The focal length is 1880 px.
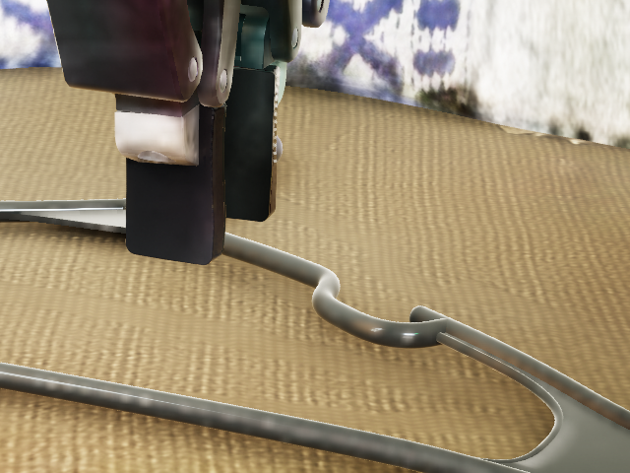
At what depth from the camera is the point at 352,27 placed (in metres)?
0.744

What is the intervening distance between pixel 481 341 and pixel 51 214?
6.53 inches

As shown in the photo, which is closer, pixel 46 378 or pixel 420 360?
pixel 46 378

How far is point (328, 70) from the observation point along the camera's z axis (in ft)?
2.484

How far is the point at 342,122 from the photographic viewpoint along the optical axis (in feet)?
2.413

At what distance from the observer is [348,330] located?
1.707 ft

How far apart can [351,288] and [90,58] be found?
0.206m

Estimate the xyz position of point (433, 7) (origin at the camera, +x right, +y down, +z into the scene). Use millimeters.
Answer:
(46, -90, 738)

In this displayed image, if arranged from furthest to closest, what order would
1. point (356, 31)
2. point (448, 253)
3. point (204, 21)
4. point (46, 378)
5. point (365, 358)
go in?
point (356, 31), point (448, 253), point (365, 358), point (46, 378), point (204, 21)

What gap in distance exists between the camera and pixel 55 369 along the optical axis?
50.9 centimetres

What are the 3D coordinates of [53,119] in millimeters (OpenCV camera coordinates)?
(-100, -45, 721)

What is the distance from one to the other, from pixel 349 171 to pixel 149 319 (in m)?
0.159

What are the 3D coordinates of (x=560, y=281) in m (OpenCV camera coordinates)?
(0.077, 0.014, 0.592)

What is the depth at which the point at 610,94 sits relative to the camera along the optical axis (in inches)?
28.59

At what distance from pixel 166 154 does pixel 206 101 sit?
0.014m

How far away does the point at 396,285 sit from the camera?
585mm

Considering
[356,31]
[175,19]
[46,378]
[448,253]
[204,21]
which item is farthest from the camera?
[356,31]

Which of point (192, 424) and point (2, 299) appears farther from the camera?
point (2, 299)

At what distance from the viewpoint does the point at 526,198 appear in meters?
0.660

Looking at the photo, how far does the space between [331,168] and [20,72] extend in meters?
0.159

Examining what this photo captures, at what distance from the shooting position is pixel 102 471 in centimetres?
45.4

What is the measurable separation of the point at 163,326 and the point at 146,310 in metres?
0.013
